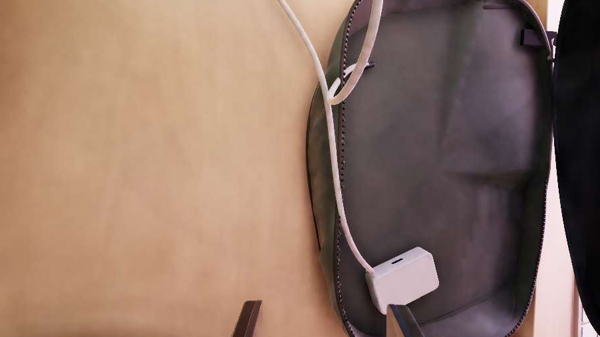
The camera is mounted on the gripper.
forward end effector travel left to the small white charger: 8.3 centimeters
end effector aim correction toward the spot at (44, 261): 13.2 centimeters to the left; 0.8 centimeters up
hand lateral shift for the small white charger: 5.2 centimeters to the right
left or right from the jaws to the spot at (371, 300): Right
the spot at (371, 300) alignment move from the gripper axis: 3.7 centimeters to the right; 4.1 centimeters down
